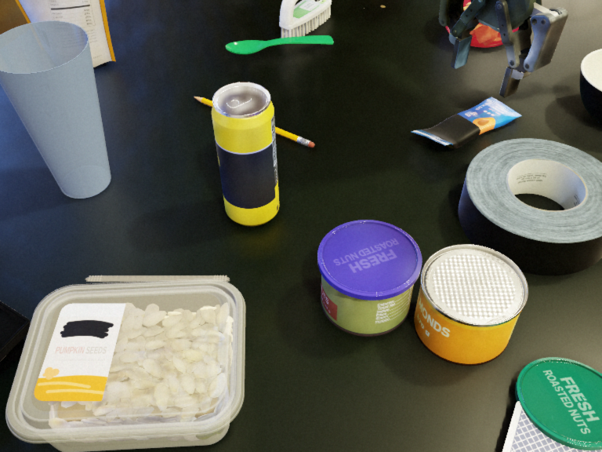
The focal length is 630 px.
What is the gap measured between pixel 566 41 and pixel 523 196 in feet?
1.138

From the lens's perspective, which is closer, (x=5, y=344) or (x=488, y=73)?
(x=5, y=344)

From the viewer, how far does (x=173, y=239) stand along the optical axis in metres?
0.652

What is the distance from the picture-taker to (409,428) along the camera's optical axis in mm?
507

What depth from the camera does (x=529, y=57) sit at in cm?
62.7

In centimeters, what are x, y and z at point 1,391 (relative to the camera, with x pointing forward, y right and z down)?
(53.5, -25.4, 14.0)

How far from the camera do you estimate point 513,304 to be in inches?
20.31

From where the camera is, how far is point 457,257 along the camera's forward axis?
0.552 meters

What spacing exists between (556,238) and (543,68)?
1.220 feet

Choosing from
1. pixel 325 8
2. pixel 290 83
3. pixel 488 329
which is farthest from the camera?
pixel 325 8

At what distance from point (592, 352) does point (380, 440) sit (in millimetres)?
209

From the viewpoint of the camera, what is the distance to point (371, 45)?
90.7cm

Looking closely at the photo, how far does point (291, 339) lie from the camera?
0.566 m

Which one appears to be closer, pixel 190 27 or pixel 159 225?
pixel 159 225

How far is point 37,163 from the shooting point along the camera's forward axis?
2.419ft

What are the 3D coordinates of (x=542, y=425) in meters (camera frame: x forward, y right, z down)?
(0.487, 0.187, 0.154)

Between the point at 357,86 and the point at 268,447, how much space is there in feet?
1.654
